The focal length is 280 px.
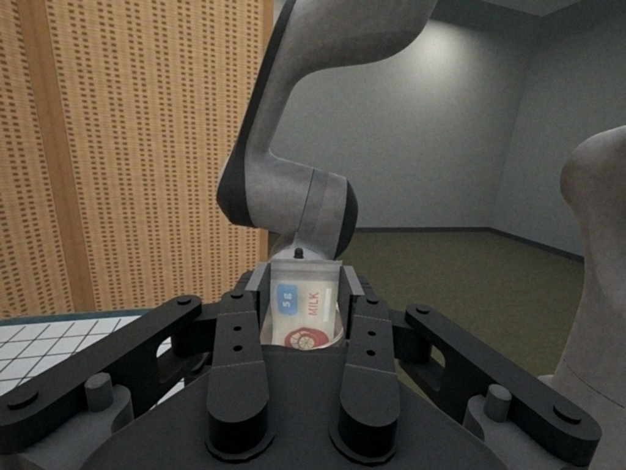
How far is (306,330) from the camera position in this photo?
0.158 metres

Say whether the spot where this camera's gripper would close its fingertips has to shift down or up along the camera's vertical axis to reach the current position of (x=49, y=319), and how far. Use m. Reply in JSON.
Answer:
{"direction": "down", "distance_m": 0.136}

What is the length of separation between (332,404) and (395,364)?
65.15 inches

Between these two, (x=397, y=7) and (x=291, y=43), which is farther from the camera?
(x=291, y=43)

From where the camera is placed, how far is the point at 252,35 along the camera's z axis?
38.75 inches

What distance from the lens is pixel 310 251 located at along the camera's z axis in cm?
33.7

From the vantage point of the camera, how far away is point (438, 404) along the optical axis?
9.4 cm

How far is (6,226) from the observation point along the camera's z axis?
0.801 meters

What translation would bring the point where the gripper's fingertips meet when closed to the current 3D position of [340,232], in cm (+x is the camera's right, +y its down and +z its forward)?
(3.8, -3.0, 19.8)

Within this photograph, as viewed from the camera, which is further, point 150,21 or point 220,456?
point 150,21

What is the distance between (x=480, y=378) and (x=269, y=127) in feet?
0.976

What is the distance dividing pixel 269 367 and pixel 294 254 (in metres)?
0.232

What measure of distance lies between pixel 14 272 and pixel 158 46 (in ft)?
2.666

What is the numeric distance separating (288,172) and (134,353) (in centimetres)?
28.1

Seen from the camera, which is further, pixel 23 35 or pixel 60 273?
pixel 60 273

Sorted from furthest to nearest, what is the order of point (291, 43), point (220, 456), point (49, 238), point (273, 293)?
point (49, 238) → point (291, 43) → point (273, 293) → point (220, 456)

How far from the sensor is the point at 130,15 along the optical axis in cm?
86.2

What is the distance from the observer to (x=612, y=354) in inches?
9.84

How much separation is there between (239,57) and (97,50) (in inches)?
16.71

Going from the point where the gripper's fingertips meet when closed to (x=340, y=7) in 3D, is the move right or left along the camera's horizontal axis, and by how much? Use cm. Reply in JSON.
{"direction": "right", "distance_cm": 2.8}

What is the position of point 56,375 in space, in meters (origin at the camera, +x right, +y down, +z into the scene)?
(-0.062, 0.034, 0.068)

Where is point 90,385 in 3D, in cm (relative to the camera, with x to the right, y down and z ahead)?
(-5.2, 3.5, 6.6)

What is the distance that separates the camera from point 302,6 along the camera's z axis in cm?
25.4

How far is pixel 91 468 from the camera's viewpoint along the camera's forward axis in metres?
0.050

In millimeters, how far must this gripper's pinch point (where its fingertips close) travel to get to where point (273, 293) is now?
18

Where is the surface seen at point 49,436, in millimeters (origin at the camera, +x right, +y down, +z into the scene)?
(-57, 44, 62)

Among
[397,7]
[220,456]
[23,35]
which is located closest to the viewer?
[220,456]
